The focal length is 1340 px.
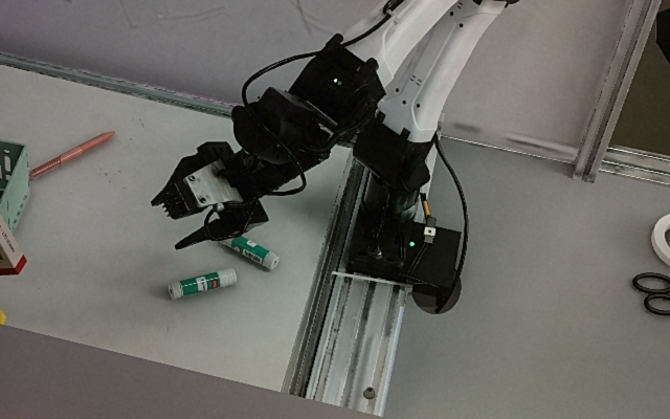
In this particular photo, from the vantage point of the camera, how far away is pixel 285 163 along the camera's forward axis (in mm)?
1431

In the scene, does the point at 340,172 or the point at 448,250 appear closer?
the point at 448,250

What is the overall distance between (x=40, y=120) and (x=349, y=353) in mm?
550

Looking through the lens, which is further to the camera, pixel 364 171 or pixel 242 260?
pixel 364 171

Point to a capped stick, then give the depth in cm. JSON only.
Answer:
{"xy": [181, 285], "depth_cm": 160.0}

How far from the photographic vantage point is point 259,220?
1470 mm

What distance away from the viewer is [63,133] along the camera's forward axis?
1.783m

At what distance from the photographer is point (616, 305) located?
1680 mm

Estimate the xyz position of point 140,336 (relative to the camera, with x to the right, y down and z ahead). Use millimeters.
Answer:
(-227, 148, 1564)

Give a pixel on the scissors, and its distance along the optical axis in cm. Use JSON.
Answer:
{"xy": [653, 292], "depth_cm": 169.5}

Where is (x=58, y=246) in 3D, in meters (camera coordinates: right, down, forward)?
(-0.340, 0.046, 1.645)

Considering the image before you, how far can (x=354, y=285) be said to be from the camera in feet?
5.389

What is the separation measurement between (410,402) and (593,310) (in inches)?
11.24

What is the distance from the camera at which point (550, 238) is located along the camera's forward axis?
174.8 cm

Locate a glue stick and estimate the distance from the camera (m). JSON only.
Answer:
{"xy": [270, 262], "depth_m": 1.647}

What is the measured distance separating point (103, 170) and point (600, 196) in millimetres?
666

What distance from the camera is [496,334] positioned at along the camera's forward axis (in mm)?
1623

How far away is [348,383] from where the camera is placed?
1548mm

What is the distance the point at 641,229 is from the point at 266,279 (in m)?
0.511

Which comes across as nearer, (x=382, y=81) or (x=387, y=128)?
(x=382, y=81)
